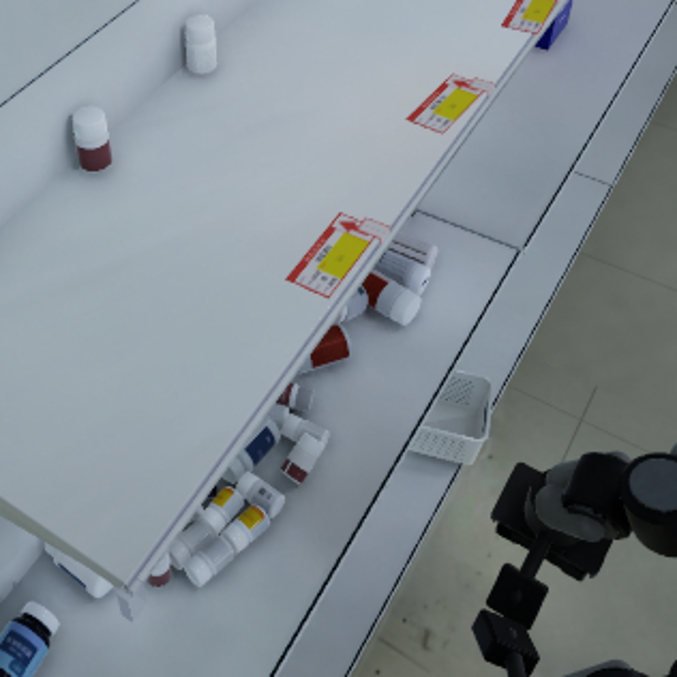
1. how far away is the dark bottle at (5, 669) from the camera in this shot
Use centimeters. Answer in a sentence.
The depth at the dark bottle at (5, 669) is 101.7 cm.
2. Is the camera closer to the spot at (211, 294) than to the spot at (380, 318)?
yes
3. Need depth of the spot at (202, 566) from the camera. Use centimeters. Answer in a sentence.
Seen from the camera, the spot at (202, 566) lies at a depth of 112.8 cm.
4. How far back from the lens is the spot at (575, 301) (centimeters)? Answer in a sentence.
In camera coordinates, the spot at (575, 301) has a depth of 238.7 cm.
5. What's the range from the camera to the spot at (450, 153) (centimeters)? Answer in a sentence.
The picture puts the spot at (450, 153) at a depth of 87.9 cm.
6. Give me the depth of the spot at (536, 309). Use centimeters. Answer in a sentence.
The picture puts the spot at (536, 309) at a depth of 220.5 cm.
